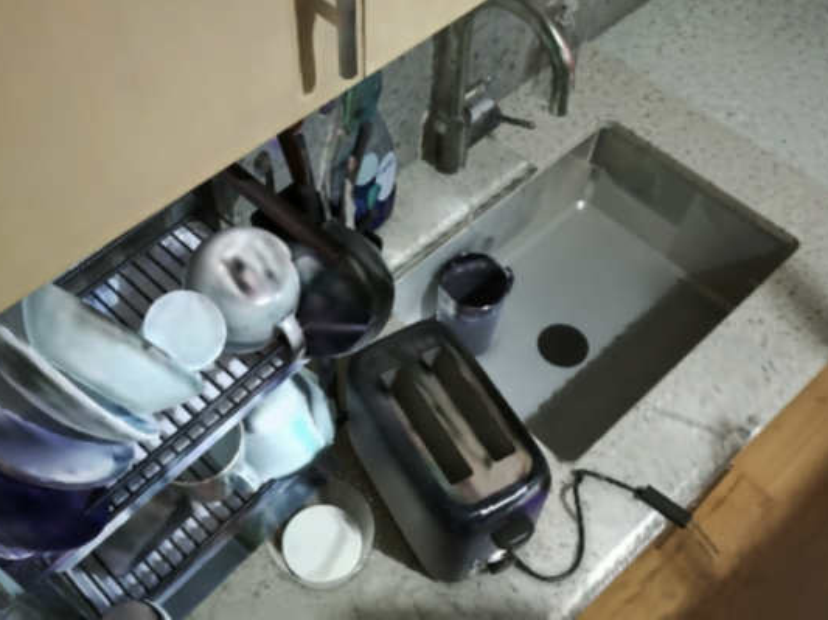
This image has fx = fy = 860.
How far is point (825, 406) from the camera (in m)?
2.065
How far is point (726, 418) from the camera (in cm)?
111.2
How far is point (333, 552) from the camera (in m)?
1.011
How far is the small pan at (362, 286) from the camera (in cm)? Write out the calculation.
Actual size: about 9.3 cm
Edge pixels: (299, 296), (392, 277)
Size in the image = sqrt((392 - 299)^2 + (296 - 277)^2) = 95 px
Depth = focal length * actual size / size in the image = 860 * 9.3 / 95 = 84.2 cm
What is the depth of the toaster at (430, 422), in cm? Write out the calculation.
Actual size: about 29.2 cm
Edge pixels: (380, 339), (514, 562)
Size in the image = sqrt((514 - 380)^2 + (562 - 339)^2) = 260 px
Depth = focal length * actual size / size in the image = 860 * 29.2 / 260 = 96.6 cm
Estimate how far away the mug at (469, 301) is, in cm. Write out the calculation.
Actual size: about 10.4 cm
Edge pixels: (438, 291), (501, 313)
Size in the image = sqrt((501 - 438)^2 + (313 - 291)^2) = 67 px
Depth = focal length * actual size / size in the image = 860 * 10.4 / 67 = 133.5 cm
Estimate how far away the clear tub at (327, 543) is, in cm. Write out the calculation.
Actual size: about 13.3 cm
Edge pixels: (260, 530), (378, 530)
Size in the image = 378 - 260 = 118 px
Depth = focal length * actual size / size in the image = 860 * 13.3 / 118 = 96.9 cm
